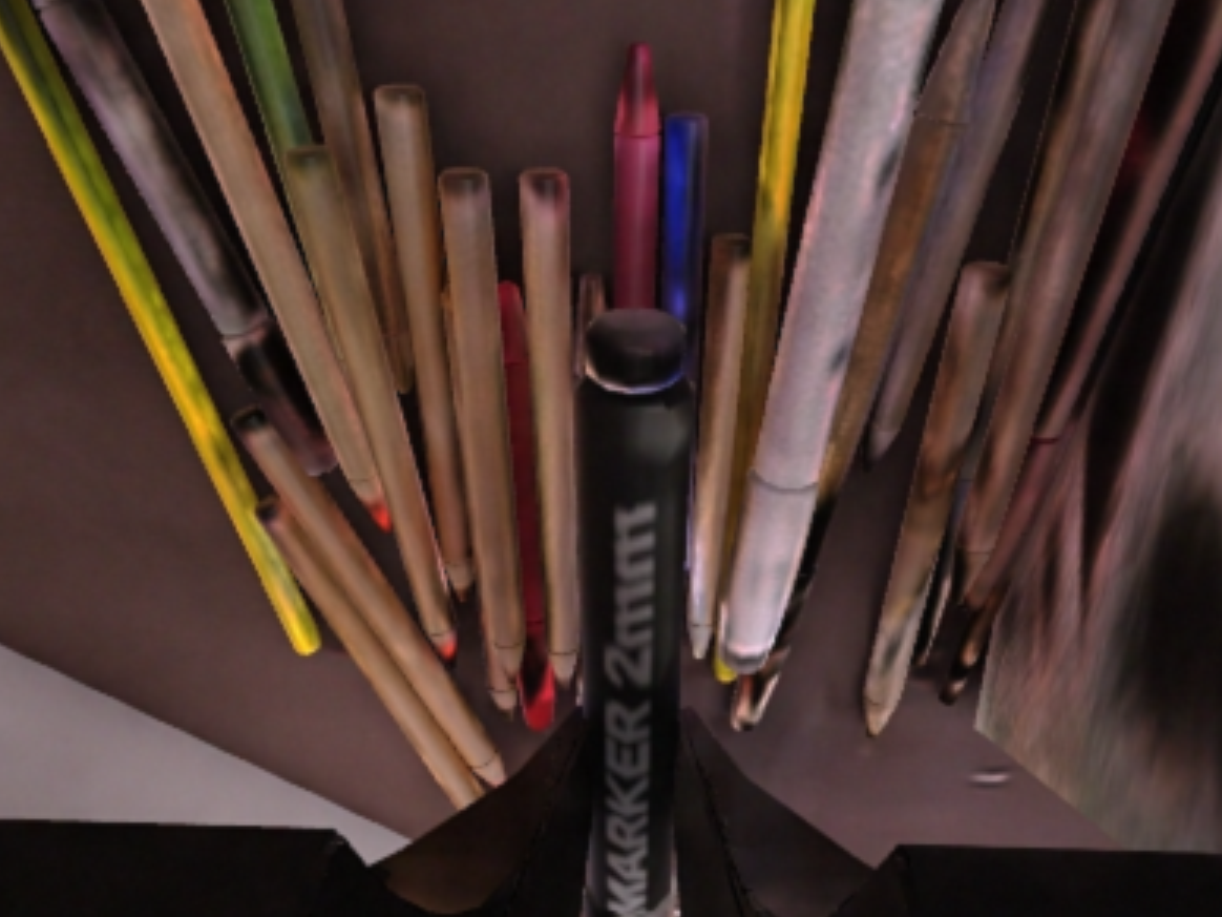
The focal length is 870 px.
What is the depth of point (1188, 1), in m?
0.13
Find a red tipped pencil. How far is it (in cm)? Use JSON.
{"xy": [250, 430], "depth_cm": 17.8}
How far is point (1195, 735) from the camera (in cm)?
12.9
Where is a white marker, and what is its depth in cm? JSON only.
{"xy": [858, 102], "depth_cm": 13.5}
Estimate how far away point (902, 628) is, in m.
0.20
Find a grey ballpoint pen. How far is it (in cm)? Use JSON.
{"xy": [165, 159], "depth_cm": 14.9}
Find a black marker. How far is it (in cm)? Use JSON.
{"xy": [615, 590], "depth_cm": 11.7}
